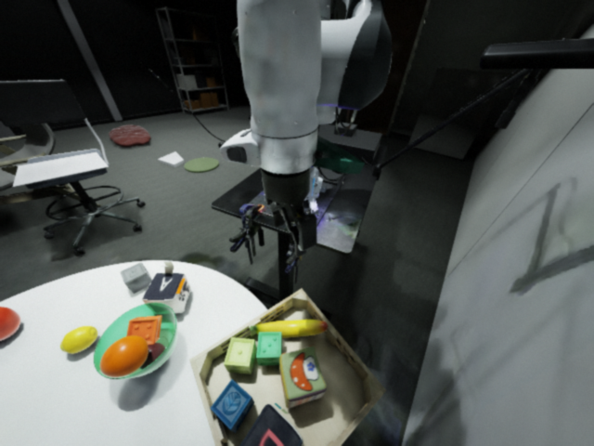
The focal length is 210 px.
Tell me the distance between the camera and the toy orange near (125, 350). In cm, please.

I'd estimate 39.5 cm.

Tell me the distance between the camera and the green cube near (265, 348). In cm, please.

I'd estimate 46.6 cm.

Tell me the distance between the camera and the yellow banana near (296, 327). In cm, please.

I'd estimate 51.7 cm.

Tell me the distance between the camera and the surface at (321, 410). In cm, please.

I'd estimate 42.8 cm.

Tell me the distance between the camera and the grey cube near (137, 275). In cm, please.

I'd estimate 60.2 cm.

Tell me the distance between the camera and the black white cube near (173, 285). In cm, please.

I'd estimate 54.7 cm.

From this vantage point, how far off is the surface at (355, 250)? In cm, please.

I'd say 181.2 cm.

